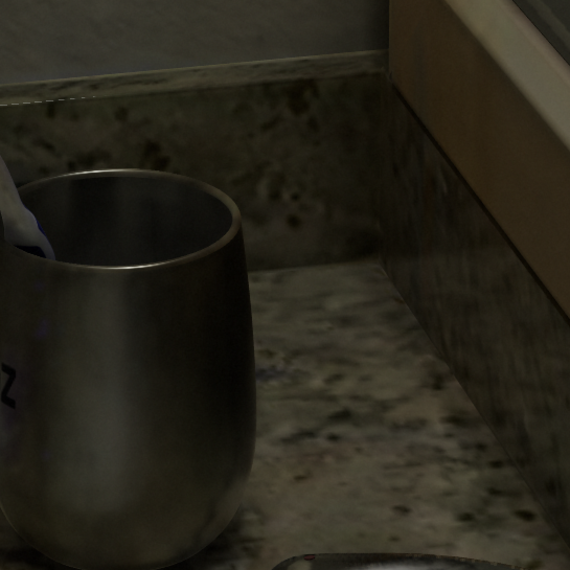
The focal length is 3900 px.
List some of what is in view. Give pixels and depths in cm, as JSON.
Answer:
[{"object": "steel cup", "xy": [73, 360], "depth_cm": 117.9}]

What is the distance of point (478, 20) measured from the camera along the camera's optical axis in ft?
4.20

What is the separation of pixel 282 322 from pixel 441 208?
0.08 meters

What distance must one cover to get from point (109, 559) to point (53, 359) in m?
0.07

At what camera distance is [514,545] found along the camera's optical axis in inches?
48.92

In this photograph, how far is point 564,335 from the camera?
122.0 centimetres

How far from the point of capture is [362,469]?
4.234 ft

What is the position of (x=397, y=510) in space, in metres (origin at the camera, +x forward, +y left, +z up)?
(1.264, -0.037, -0.073)

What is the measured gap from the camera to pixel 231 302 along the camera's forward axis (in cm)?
119.4

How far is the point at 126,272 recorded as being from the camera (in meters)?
1.17

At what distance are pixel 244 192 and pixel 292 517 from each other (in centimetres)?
19.2

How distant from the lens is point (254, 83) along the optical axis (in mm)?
1401

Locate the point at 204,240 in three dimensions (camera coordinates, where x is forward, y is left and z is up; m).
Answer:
(1.237, 0.026, 0.014)

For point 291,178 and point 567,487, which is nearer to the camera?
point 567,487

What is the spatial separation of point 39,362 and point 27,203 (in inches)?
2.63

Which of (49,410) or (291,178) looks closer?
(49,410)

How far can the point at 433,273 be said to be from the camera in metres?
1.37
